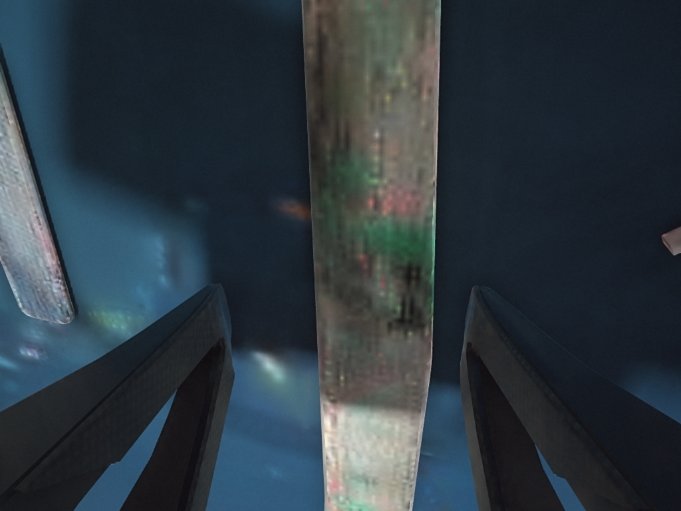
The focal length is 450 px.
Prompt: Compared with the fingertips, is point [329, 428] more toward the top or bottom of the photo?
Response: Point [329, 428] is nearer the bottom of the photo than the fingertips.

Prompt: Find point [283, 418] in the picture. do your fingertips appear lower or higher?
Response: In the picture, the fingertips appear higher than point [283, 418].

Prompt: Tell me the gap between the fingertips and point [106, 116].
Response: Around 7.4 cm, I'd say.

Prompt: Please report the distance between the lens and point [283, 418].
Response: It's roughly 14.0 cm from the lens.

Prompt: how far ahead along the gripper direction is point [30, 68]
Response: About 3.7 cm.

